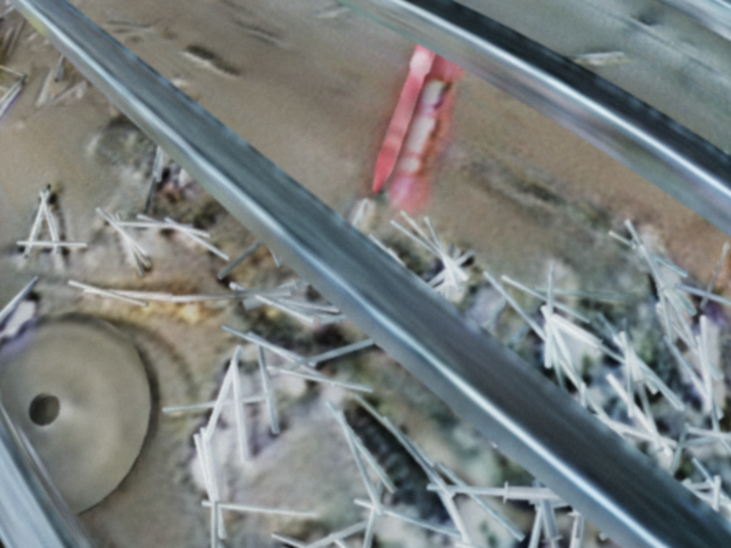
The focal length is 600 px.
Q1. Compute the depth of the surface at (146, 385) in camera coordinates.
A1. 0.241 m

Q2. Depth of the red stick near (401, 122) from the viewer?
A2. 0.306 m

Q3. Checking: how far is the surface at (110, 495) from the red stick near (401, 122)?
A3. 0.225 m

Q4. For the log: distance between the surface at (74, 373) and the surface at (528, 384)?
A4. 0.191 m

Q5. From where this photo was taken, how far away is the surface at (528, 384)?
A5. 0.163 m

